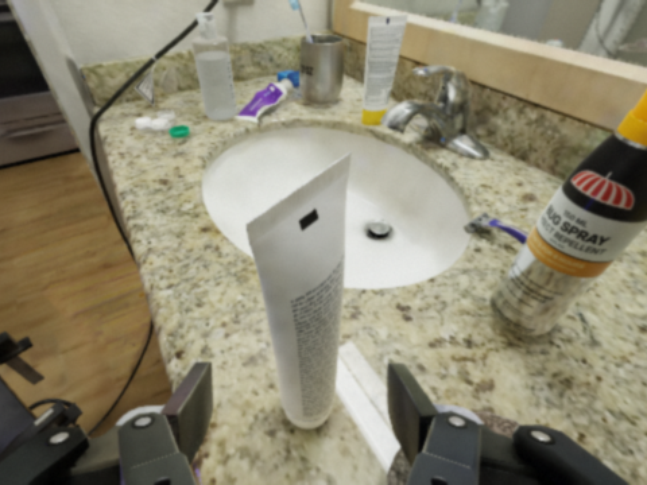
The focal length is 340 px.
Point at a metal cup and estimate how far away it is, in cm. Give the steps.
Position in the image: (317, 55)
Opposite edges: (321, 34), (321, 104)
Size in pixels = 104 - 34 = 70 px
Actual size: about 13.2 cm
Distance from the camera = focal length * actual size / size in pixels = 340 * 13.2 / 70 = 64.1 cm
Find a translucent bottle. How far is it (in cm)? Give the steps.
Position in the image: (220, 107)
Opposite edges: (199, 80), (231, 74)
Size in pixels = sqrt((231 - 199)^2 + (80 - 74)^2) = 33 px
Actual size: about 5.5 cm
Distance from the camera = focal length * actual size / size in pixels = 340 * 5.5 / 33 = 56.7 cm
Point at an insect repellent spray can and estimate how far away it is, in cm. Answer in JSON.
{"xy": [576, 233], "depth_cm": 22.2}
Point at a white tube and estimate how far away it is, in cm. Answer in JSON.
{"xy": [294, 310], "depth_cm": 14.0}
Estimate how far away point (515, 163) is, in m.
0.504
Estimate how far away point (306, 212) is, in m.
0.126
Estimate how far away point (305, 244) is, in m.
0.129
